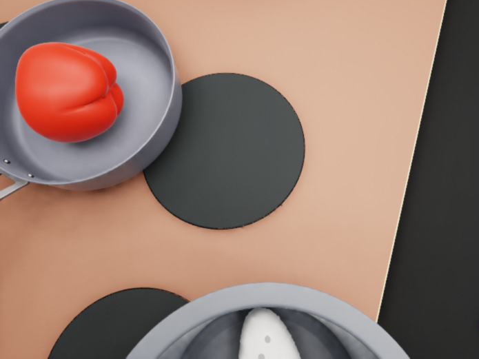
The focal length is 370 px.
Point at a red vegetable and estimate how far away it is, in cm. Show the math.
Position in the image: (91, 94)
Edge pixels: (69, 44), (69, 142)
Size in the image = 142 − 44 = 98 px
Real size ≈ 5.4 cm
Distance = focal length × real size / size in the image = 370 × 5.4 / 98 = 20.4 cm
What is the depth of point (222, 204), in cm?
22.7
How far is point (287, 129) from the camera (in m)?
0.239
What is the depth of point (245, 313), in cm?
20.7
